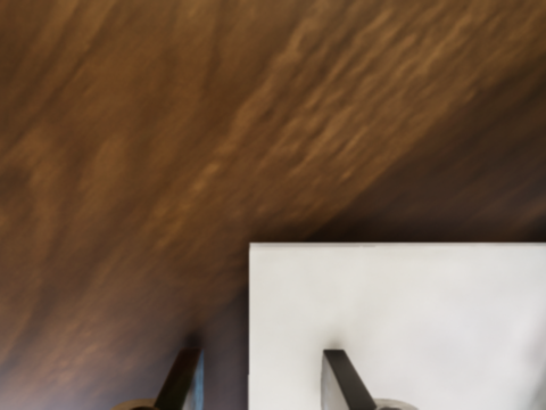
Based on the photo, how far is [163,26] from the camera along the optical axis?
3.52 inches

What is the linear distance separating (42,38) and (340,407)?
0.12 m

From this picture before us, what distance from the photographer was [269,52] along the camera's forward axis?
9.3 centimetres

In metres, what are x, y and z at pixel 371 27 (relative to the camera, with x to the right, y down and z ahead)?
(0.024, -0.043, 0.092)

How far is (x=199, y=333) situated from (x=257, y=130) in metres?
0.07

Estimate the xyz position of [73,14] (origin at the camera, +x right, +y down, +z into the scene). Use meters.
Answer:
(-0.048, -0.046, 0.087)

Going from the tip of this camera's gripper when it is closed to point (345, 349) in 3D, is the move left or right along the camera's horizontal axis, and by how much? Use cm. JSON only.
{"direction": "right", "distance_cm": 2.7}

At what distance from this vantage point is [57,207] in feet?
0.34

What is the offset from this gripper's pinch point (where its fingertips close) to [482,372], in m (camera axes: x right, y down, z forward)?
(0.072, -0.002, 0.001)

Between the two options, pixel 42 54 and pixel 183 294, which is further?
pixel 183 294

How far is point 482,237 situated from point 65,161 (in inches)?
4.77

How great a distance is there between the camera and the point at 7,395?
12.5 cm

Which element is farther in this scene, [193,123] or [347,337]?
[347,337]

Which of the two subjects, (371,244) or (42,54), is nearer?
(42,54)

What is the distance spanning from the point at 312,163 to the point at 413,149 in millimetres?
27

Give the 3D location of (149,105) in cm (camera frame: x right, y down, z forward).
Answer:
(-3.2, -2.6, 9.5)

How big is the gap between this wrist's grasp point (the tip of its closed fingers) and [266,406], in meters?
0.01

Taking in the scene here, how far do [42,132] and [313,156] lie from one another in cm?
7.3

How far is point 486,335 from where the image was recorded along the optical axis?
121 millimetres

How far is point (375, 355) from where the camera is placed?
0.12 metres

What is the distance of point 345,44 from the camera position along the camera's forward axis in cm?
9.3

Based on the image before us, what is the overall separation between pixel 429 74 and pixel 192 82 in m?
0.06

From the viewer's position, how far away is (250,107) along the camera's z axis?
0.10 meters

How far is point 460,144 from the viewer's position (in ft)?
0.34
